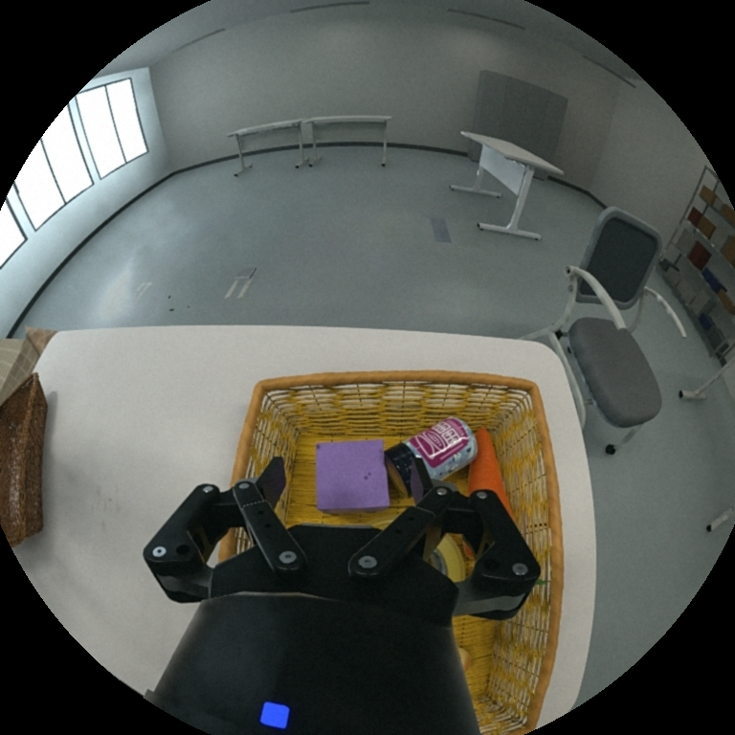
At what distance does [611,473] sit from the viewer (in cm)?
90.9

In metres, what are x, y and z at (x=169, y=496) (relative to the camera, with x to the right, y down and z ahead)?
(-0.234, 0.153, 0.243)

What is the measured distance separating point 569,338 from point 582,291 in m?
0.189

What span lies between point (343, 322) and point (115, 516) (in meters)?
1.289

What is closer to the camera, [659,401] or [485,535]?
[485,535]

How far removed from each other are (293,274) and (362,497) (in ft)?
5.510

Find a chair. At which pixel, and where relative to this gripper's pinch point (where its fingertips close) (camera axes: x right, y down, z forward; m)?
(609, 386), offset (0.812, -0.001, 0.489)

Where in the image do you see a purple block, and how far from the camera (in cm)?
(338, 486), 20.6 cm

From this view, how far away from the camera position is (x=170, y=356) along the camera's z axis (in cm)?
35.7

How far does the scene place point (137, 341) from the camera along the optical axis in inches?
14.83

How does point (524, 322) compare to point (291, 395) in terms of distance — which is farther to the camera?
point (524, 322)

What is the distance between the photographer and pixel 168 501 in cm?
23.9

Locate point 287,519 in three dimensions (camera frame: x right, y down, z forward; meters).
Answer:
(-0.080, 0.152, 0.239)

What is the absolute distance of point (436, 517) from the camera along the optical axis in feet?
0.324

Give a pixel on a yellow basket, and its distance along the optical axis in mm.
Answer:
(301,494), 254 mm

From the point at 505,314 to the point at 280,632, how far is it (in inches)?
67.08

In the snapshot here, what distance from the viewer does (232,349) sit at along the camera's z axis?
1.192ft

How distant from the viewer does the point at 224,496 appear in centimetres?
11.4

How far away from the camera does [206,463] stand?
270mm

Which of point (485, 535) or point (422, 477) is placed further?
point (422, 477)
